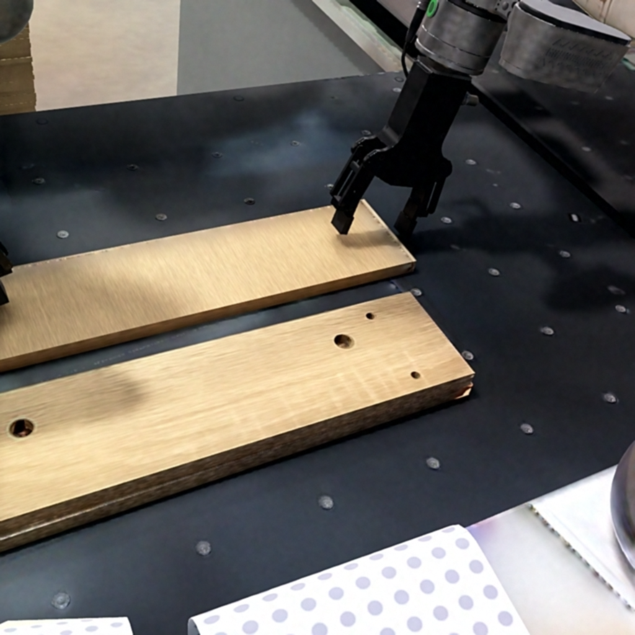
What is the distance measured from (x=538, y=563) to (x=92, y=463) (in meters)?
0.258

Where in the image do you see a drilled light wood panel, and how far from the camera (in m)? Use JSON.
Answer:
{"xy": [214, 410], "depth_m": 0.523}

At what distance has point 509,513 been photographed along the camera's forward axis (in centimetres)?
39.8

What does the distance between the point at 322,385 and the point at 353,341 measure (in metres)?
0.050

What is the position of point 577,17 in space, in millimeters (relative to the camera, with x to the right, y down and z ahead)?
(173, -200, 544)

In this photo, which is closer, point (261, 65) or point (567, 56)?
point (567, 56)

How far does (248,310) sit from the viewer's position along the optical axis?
627 millimetres

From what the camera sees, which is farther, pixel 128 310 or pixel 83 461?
pixel 128 310

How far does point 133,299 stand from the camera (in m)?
0.601

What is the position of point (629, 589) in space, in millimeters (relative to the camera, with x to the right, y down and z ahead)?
(144, 126, 377)

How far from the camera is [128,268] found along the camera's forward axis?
2.045 feet

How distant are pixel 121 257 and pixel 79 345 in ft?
0.306

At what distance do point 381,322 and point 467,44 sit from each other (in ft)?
0.687

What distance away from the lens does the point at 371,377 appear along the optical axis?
1.850ft

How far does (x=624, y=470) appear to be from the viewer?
0.388 metres

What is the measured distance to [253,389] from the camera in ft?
1.771

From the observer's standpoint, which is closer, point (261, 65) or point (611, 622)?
point (611, 622)

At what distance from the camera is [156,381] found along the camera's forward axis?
0.532m
